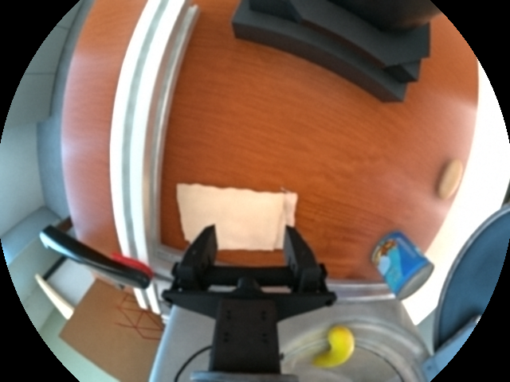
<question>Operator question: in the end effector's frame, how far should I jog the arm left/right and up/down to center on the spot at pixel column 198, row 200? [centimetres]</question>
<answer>5.2 to the left, then 1.7 up</answer>
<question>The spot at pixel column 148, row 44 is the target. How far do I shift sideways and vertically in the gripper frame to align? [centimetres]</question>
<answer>8.3 to the left, then 16.7 up</answer>
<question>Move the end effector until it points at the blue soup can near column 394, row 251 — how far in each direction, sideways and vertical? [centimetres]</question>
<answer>18.3 to the right, then 4.7 down</answer>
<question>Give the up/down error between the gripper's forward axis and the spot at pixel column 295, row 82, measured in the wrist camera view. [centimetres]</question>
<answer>12.7 up</answer>
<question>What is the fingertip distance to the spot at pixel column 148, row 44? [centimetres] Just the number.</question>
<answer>18.7</answer>
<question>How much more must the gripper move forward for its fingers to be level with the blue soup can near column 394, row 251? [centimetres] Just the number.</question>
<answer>0.8</answer>
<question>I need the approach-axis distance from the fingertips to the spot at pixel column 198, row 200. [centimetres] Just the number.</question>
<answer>3.5</answer>
